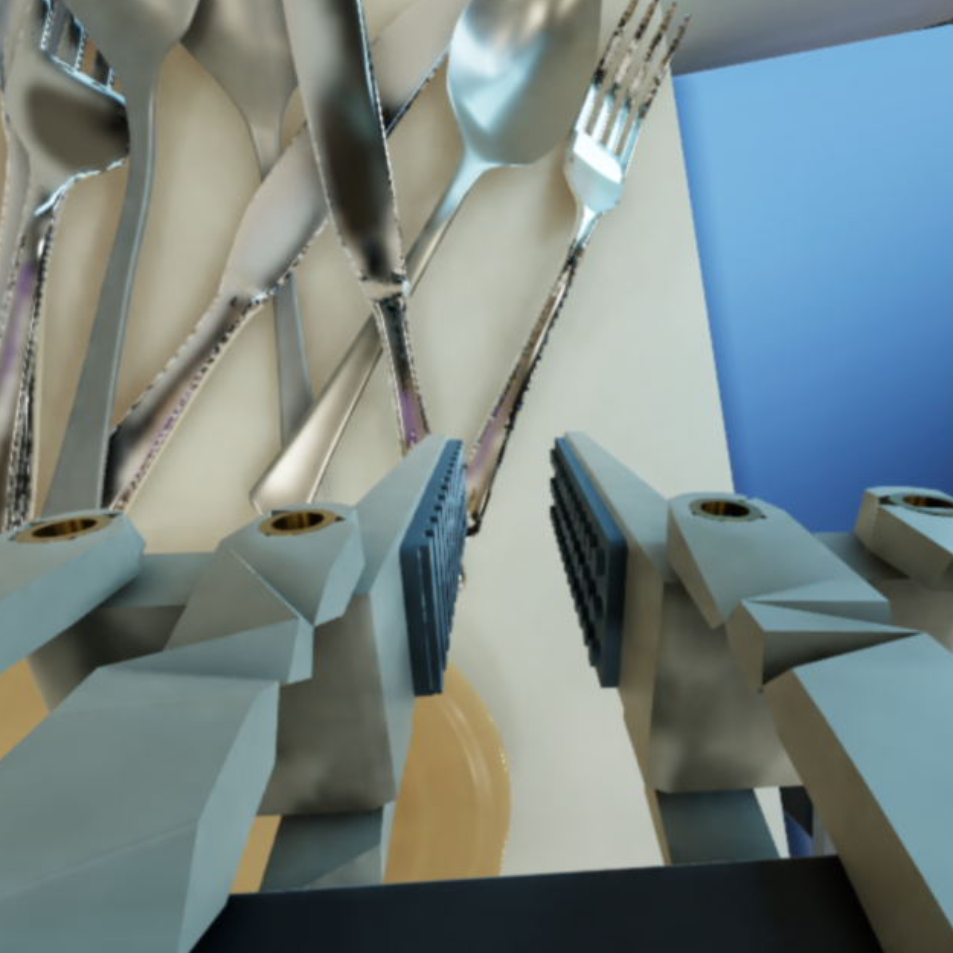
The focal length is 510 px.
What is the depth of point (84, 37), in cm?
12.9
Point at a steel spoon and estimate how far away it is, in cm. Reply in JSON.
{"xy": [503, 40], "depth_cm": 16.1}
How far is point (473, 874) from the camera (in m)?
0.215
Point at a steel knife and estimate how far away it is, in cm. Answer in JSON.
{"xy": [334, 102], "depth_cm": 13.0}
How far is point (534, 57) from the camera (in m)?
0.166
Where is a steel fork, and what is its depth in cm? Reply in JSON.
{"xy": [73, 142], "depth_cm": 12.8}
